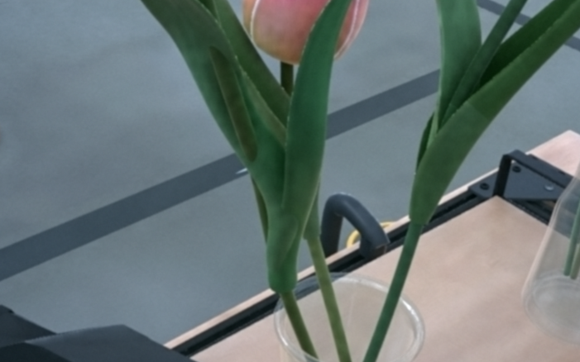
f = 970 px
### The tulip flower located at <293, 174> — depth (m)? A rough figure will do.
0.22 metres.

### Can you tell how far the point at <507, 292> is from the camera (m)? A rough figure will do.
0.53 metres.

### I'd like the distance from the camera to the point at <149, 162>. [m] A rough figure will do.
2.35 metres.

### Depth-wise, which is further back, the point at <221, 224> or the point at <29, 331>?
The point at <221, 224>.

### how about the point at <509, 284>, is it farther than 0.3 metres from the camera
Yes.

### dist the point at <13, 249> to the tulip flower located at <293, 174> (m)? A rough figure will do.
1.91 metres.

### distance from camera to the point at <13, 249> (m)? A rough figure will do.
2.03 metres.

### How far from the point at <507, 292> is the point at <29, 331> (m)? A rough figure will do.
0.38 metres.

